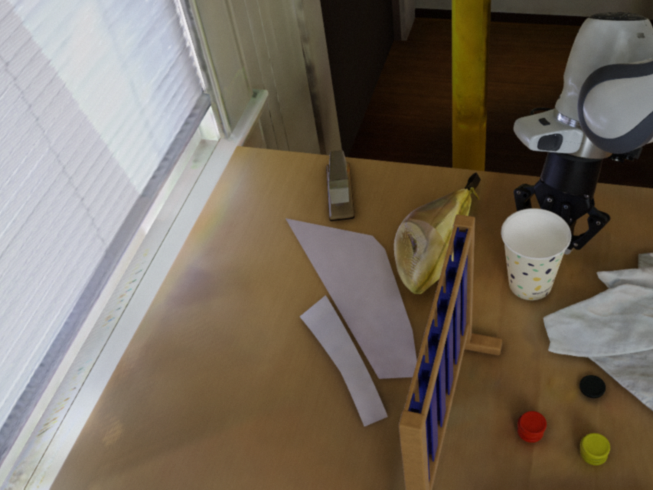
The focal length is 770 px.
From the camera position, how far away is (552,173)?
103.8cm

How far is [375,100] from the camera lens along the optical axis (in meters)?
2.62

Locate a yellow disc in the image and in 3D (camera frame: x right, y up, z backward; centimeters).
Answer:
[598, 450], at (32.0, -24.2, -90.9)

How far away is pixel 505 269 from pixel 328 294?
262 mm

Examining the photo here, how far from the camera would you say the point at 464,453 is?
951 mm

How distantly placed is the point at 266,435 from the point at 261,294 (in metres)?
0.23

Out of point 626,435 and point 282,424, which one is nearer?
point 626,435

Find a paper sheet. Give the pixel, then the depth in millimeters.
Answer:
(366, 285), 1143 millimeters

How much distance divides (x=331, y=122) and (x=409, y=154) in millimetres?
430

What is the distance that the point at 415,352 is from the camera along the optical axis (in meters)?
1.05

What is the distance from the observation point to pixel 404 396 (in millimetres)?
1014

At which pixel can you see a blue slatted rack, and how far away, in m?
(415, 422), 0.716 m

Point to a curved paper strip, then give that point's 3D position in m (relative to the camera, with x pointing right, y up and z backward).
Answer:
(326, 325), at (0.000, -0.113, -1.087)

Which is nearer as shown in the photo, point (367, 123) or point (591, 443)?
point (591, 443)

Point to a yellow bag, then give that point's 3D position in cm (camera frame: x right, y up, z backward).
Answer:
(432, 230), at (15.5, 2.1, -113.6)

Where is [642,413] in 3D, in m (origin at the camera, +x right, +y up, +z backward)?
(0.392, -0.208, -0.958)

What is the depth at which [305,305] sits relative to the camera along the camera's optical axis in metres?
1.13

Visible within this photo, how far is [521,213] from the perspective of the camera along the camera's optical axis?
1057mm

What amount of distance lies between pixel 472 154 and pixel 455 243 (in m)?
0.92

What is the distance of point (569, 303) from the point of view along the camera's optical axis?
1.08 m

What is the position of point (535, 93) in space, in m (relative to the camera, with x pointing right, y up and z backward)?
(0.688, 0.500, -2.543)

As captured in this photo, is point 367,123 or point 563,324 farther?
point 367,123

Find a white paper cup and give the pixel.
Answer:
(546, 230)
